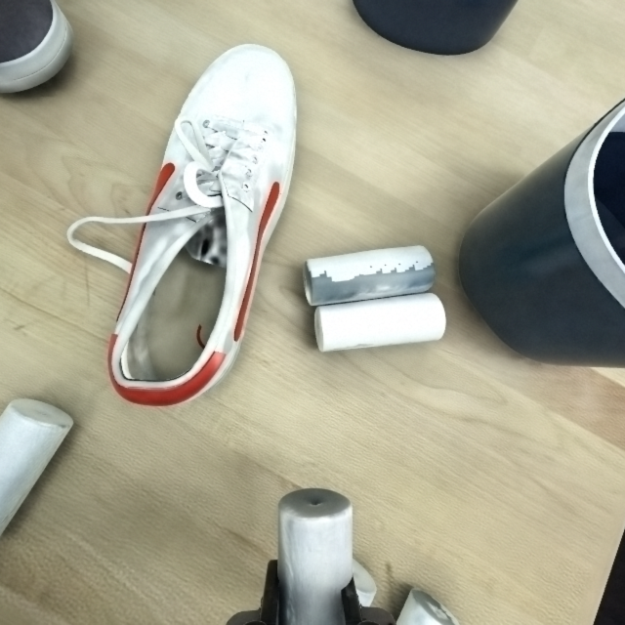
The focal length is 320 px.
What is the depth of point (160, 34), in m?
0.248
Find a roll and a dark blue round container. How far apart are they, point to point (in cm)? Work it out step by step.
Roll: pixel (312, 520), depth ≈ 13.0 cm
Dark blue round container: pixel (611, 210), depth ≈ 24.1 cm
Difference in the image plane ≈ 27.9 cm
Depth difference = 24.1 - 13.0 = 11.1 cm
Distance = √(difference in the image plane² + depth difference²) = √(27.9² + 11.1²) = 30.0 cm
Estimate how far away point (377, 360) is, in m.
0.224
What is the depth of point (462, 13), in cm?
23.3
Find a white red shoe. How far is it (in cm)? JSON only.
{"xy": [197, 223], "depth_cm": 16.6}
